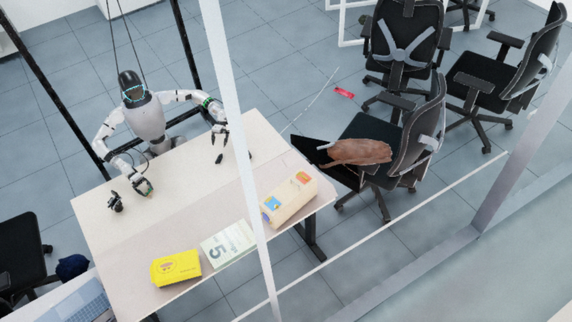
**Question:** Camera-to-spot at pixel column 224, row 218 range? Report lengths in m. Tell me briefly.
**Answer:** Roughly 2.2 m.

**Question:** Camera-to-spot at pixel column 257, row 276 range? Report lengths in m. Tell me briefly.
**Answer:** Roughly 2.8 m.

**Question:** Camera-to-wooden toy lock box near column 296, row 194 range? Report lengths in m. Tell me briefly.
**Answer:** Roughly 2.1 m.

**Question:** Camera-to-spot at pixel column 313, row 118 range? Report lengths in m. Tell me briefly.
**Answer:** Roughly 3.7 m.

